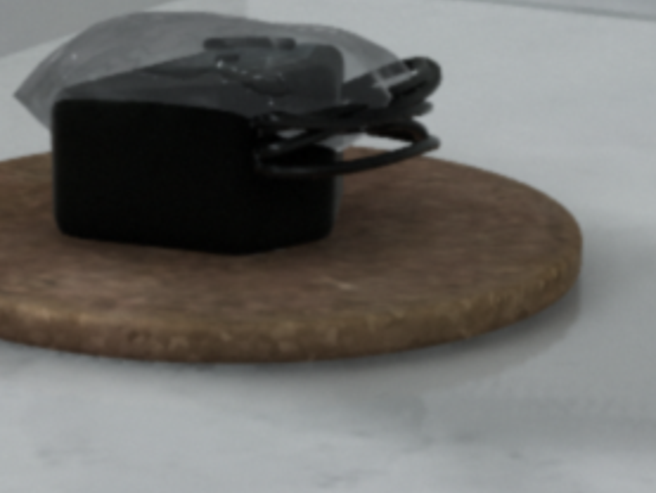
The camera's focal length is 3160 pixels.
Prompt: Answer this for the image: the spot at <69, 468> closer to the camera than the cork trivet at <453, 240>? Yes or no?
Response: Yes.

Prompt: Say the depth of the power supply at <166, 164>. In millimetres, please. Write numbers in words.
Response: Seven hundred ninety-nine millimetres.

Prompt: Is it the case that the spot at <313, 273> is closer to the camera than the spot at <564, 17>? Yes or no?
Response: Yes.

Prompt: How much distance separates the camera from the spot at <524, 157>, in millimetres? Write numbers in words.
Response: Nine hundred fifty-one millimetres.

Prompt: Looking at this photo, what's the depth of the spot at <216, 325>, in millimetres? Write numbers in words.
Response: Seven hundred forty-eight millimetres.

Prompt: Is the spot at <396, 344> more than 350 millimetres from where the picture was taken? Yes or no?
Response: Yes.

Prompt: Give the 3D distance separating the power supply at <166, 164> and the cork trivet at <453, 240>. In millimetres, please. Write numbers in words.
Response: Seventy-nine millimetres.

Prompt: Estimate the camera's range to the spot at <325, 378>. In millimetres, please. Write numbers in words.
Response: Seven hundred forty-four millimetres.

